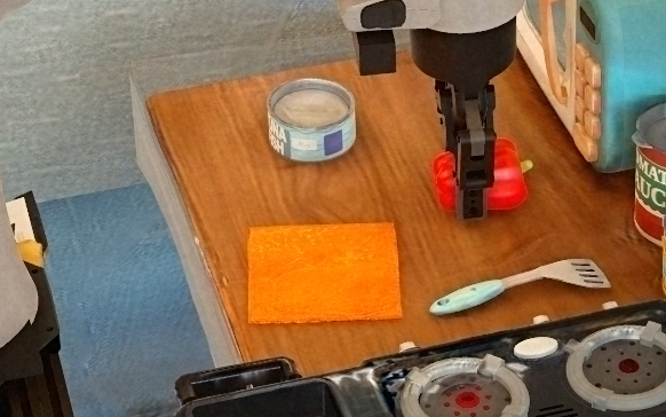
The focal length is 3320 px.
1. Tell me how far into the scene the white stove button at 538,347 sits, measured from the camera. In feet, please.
Approximately 7.2 ft
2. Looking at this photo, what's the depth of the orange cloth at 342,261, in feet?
Approximately 7.7 ft
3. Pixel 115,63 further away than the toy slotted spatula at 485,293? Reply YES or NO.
YES
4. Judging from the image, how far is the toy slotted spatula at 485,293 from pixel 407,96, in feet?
Approximately 0.8 ft
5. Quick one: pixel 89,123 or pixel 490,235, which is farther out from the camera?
Pixel 89,123
